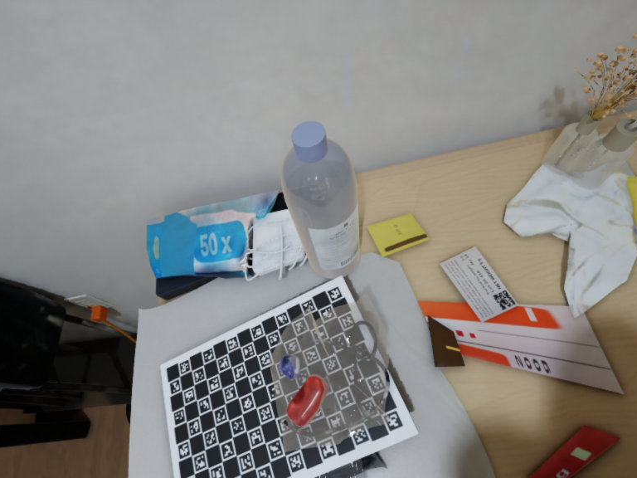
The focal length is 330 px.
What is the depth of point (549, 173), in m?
0.51
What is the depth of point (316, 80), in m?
0.42
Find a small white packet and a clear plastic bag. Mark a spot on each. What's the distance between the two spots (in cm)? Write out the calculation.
Small white packet: pixel (473, 265), depth ≈ 46.5 cm
Clear plastic bag: pixel (313, 414), depth ≈ 36.9 cm
Difference across the image ≈ 28.1 cm
Depth difference = 46.5 − 36.9 = 9.6 cm
Straight-line distance = √(difference across the image² + depth difference²) = √(28.1² + 9.6²) = 29.7 cm
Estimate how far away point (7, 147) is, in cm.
43.8
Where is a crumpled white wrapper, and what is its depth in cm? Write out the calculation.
Position in the image: (609, 221)
Edge pixels: (549, 170), (627, 276)
Span in pixels = √((627 − 549)² + (276 − 170)²) = 132 px
Physical span ≈ 18.2 cm
Distance from the camera = focal length × physical span ÷ span in pixels = 330 × 18.2 ÷ 132 = 45.5 cm
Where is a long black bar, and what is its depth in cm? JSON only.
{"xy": [47, 433], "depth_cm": 105.7}
